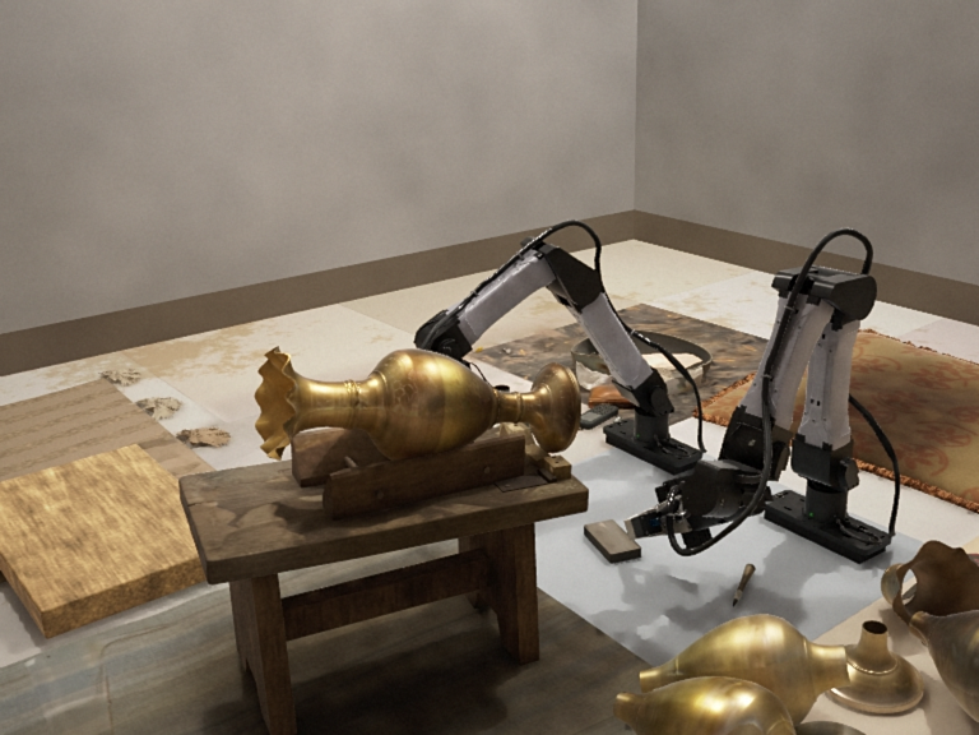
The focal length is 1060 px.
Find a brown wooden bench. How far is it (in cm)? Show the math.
Pixel: (468, 500)
Edges: (230, 603), (588, 495)
Apparent size = √((588 - 230)² + (603 - 495)²) = 374 px
Actual size ≈ 45.0 cm
Depth = focal length · actual size / apparent size = 1060 · 45.0 / 374 = 127.5 cm
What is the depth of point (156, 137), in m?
2.48
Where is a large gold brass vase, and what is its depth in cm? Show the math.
Pixel: (444, 412)
Edges: (257, 403), (580, 403)
Apparent size = 580 - 257 = 323 px
Actual size ≈ 39.8 cm
Depth = focal length · actual size / apparent size = 1060 · 39.8 / 323 = 130.6 cm
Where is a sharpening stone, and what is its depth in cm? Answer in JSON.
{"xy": [617, 548], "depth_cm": 158.6}
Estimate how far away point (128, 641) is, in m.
1.43
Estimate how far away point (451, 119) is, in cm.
294.8
